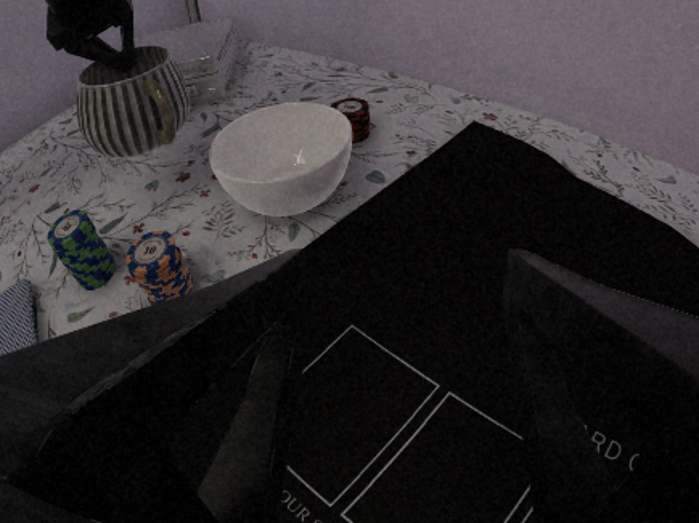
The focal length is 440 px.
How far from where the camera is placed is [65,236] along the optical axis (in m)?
0.30

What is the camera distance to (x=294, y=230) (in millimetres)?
359

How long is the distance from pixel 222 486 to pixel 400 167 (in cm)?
36.3

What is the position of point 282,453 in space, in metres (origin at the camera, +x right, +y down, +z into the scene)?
(-0.014, 0.037, 0.079)

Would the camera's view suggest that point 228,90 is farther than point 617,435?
Yes

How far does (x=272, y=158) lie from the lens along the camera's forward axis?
0.41m

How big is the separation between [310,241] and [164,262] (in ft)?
0.38

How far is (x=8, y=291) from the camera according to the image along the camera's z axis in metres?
0.33

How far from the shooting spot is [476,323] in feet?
0.91

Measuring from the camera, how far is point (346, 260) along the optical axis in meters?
0.33

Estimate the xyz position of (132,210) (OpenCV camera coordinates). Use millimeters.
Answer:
(-218, -46, 401)

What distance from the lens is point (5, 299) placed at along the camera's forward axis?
32.0cm

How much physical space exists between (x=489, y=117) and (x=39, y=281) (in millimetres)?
499

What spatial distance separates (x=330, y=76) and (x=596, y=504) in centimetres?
58.3

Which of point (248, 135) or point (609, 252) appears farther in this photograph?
point (248, 135)

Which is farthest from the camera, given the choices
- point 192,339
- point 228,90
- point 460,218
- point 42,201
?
point 228,90

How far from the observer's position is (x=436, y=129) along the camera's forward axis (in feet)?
1.46
